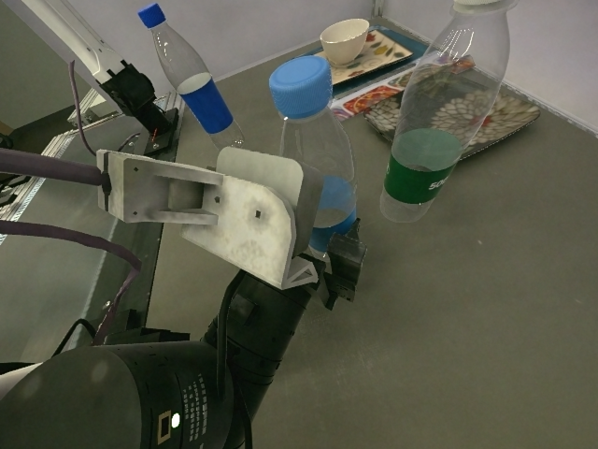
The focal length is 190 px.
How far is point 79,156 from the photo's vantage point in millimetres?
635

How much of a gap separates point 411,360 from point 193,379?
21.9 cm

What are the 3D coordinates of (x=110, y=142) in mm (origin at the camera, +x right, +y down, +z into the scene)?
(-621, -270, 634)

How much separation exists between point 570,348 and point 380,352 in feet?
0.554

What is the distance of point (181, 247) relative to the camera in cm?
34.7

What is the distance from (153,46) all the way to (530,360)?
1.098m

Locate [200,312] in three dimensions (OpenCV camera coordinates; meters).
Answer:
(-0.143, 0.128, 0.279)

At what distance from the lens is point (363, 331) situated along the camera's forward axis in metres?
0.223

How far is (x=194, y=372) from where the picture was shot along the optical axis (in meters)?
0.077

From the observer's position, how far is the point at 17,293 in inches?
15.17

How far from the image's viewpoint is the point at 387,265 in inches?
9.94

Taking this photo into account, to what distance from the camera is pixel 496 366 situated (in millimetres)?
185

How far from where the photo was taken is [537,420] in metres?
0.164

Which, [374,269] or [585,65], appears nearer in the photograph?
[374,269]

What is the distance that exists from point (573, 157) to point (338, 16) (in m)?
0.794

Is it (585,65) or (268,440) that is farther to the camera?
(585,65)

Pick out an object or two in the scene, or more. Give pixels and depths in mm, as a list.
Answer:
- blue bottle cap (298, 96): 93 mm
- clear bottle (169, 47): 279 mm
- white dish (348, 43): 452 mm

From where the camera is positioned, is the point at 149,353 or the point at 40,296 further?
the point at 40,296
